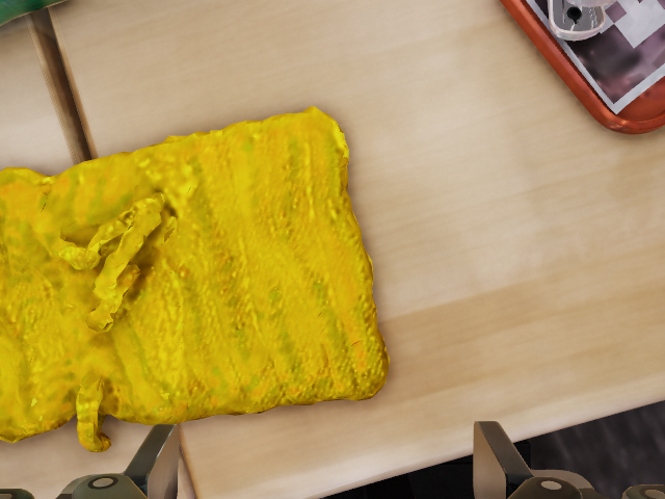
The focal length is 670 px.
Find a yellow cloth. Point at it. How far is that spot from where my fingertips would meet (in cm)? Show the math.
Where the fingertips would meet: pixel (328, 446), depth ≈ 18.9 cm
Yellow cloth: pixel (134, 273), depth ≈ 38.0 cm
Ahead = object depth - fingertip depth = 38.0 - 18.9 = 19.1 cm
Right of the fingertips ≈ -11.1 cm
Down from the fingertips ≈ -4.2 cm
Total distance = √(ahead² + right² + down²) = √(19.1² + (-11.1)² + (-4.2)²) = 22.5 cm
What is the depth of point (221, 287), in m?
0.398
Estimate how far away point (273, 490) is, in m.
0.419
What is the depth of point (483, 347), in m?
0.415
